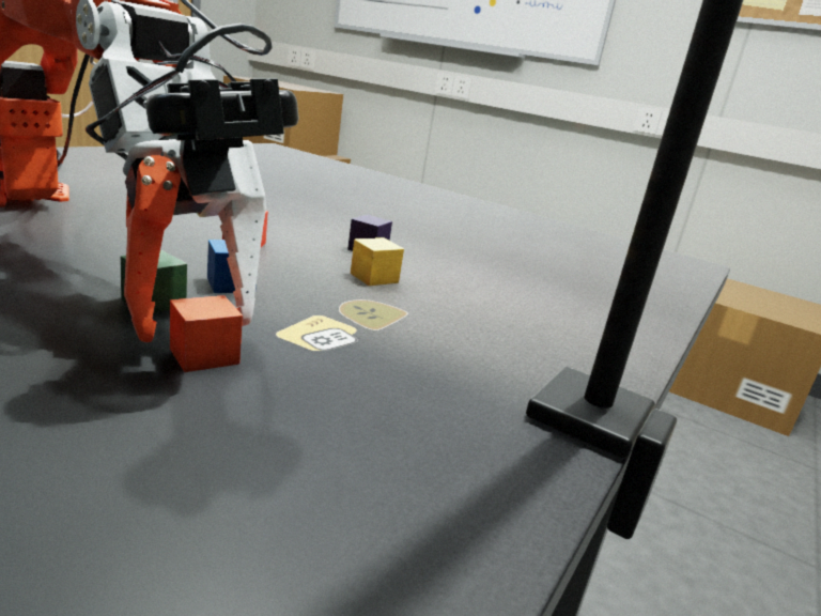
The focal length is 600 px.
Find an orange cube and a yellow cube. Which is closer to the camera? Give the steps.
Orange cube: at (203, 338), depth: about 31.3 cm
Yellow cube: at (372, 252), depth: about 46.9 cm
Compare the depths: 31.3 < 46.9
Closer to the camera: orange cube
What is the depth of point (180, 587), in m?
0.19
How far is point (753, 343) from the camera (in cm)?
192.6
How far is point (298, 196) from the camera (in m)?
0.73
